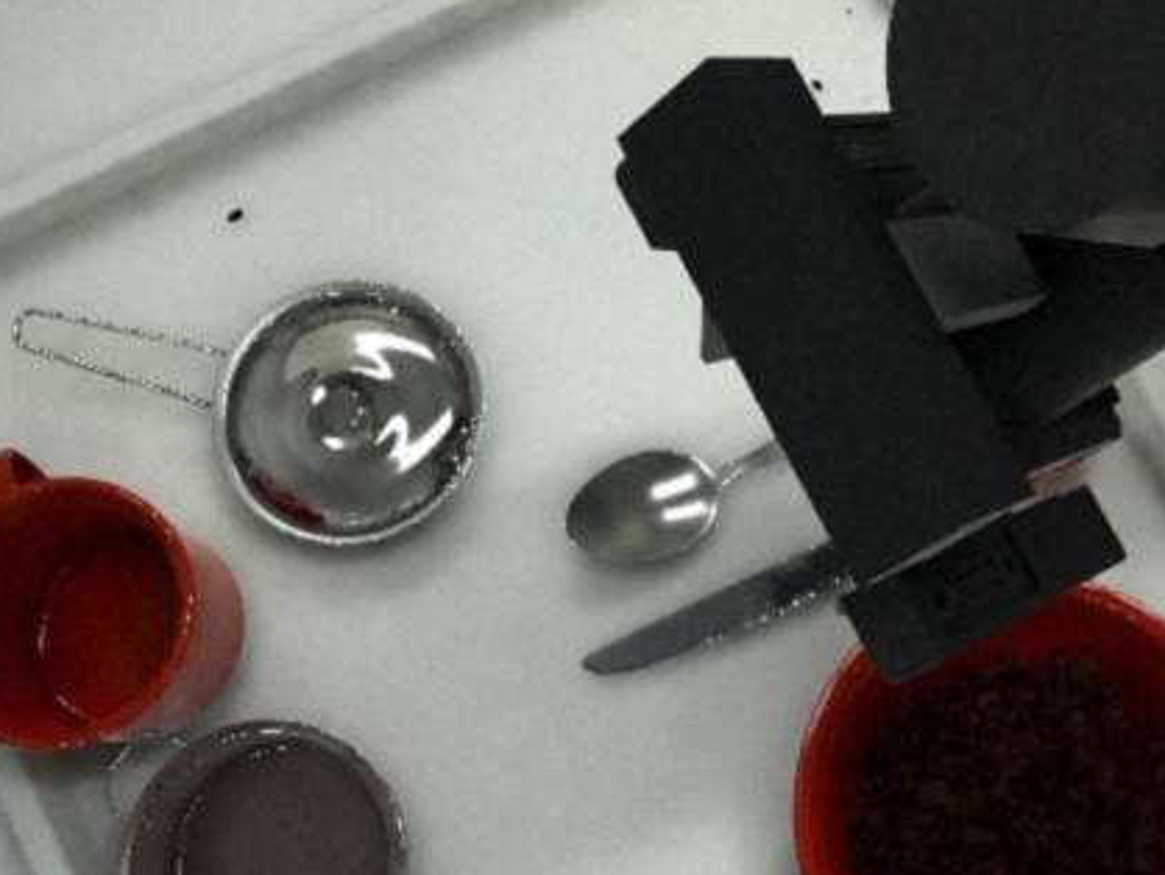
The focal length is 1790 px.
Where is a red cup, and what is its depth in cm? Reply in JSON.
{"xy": [20, 589], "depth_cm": 65.3}
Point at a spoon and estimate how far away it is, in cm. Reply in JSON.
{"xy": [631, 508], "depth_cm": 67.9}
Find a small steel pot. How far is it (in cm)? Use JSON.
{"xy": [291, 868], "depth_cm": 65.3}
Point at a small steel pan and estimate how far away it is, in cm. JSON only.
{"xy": [430, 313], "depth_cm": 67.5}
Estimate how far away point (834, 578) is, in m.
0.677
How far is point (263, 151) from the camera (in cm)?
71.7
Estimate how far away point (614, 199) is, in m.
0.716
